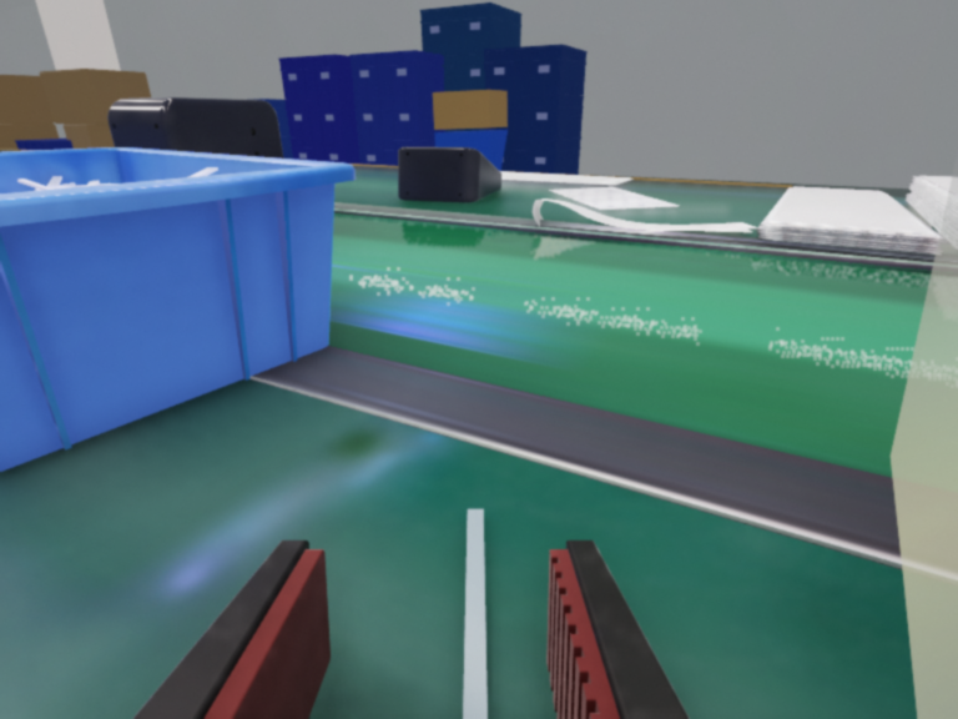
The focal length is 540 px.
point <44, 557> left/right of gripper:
Left
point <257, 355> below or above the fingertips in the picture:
Above
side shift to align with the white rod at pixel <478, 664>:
0.7 cm right
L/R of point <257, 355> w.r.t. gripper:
Left
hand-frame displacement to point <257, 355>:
8.4 cm left, 2.0 cm up, 13.6 cm forward
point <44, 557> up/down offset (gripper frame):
1.4 cm down
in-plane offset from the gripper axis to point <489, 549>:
1.0 cm right, 1.3 cm down
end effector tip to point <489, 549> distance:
4.4 cm
